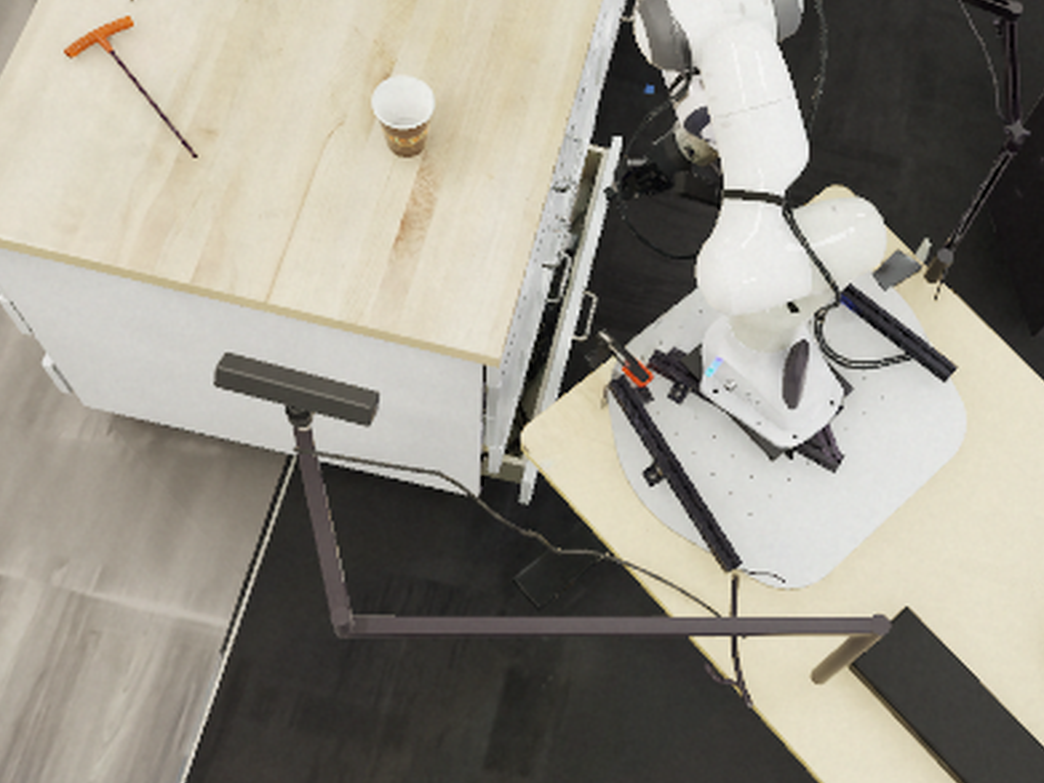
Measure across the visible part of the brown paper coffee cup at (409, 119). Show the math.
True span ~ 11.1 cm
Edges: (393, 77), (421, 149)
Apparent span = sqrt((421 - 393)**2 + (149 - 77)**2) = 77 px
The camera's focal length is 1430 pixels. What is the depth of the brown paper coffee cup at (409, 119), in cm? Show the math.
Distance = focal length * true span / apparent span = 1430 * 11.1 / 77 = 206.1 cm
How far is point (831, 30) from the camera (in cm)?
346.3
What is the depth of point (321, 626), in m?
2.71
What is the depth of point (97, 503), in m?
2.73
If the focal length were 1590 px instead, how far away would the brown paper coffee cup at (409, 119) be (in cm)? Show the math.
Distance = focal length * true span / apparent span = 1590 * 11.1 / 77 = 229.2 cm
